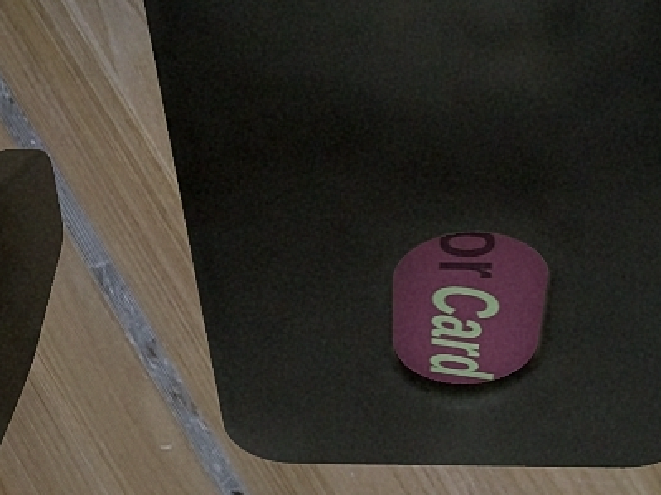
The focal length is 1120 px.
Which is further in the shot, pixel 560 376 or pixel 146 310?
pixel 146 310

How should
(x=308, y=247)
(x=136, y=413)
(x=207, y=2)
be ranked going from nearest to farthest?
(x=207, y=2) → (x=308, y=247) → (x=136, y=413)

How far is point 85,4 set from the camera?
0.499m

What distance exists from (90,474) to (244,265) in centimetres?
52.9

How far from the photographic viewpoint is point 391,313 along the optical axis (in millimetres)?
135

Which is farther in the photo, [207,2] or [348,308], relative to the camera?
[348,308]

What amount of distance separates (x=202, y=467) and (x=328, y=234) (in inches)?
18.11

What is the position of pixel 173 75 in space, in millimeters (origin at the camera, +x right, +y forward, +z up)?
(-15, 109, 17)

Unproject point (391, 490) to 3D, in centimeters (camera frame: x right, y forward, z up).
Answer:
(2.7, 49.2, -10.7)

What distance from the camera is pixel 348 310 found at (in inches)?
5.27

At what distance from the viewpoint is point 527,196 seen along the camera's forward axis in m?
0.119

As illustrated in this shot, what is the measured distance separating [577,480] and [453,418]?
299 mm

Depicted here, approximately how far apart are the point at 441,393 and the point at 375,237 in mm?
31

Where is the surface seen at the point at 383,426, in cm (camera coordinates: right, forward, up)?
(0.7, 15.1, -2.4)

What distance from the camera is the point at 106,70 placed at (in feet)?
1.659

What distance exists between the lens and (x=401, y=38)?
10.5 centimetres

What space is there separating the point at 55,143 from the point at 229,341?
0.428m

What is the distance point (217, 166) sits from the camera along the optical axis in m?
0.118

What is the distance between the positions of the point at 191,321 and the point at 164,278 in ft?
0.078

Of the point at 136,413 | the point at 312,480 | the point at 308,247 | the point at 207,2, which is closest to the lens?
the point at 207,2

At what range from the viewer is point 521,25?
0.103 m

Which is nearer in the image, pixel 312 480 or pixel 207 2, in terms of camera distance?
pixel 207 2

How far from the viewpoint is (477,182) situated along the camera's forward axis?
11.8cm
